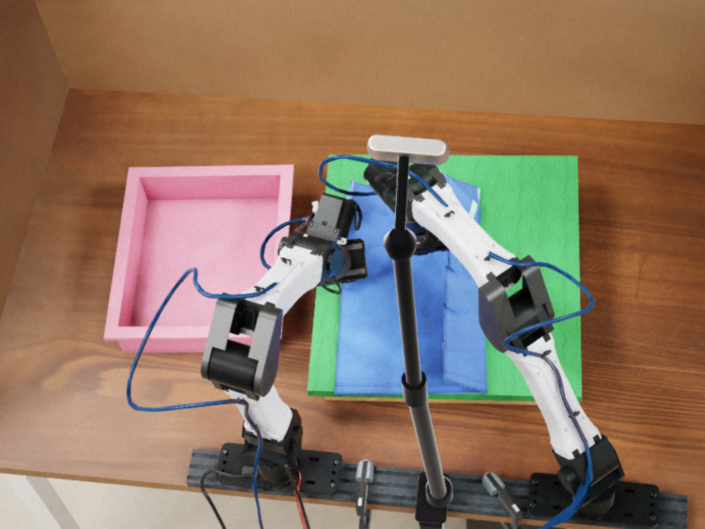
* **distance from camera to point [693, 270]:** 2.48 metres.
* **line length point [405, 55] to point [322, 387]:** 0.64 metres.
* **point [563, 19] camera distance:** 2.45 metres.
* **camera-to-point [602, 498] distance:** 2.18 metres.
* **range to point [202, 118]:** 2.75 metres.
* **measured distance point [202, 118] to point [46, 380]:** 0.60 metres.
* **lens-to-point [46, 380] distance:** 2.48 metres.
